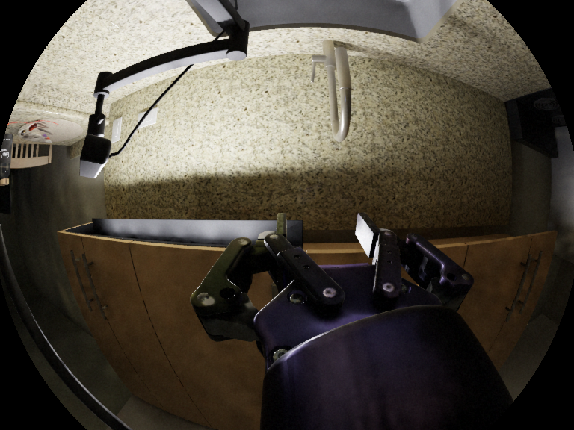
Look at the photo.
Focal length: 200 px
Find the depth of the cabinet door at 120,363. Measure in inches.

20.1in.

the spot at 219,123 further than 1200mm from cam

No.

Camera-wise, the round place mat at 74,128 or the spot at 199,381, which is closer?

The spot at 199,381.

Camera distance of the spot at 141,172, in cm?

66.9cm.

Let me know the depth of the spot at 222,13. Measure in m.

0.122m.

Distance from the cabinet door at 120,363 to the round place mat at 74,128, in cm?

111.7cm.

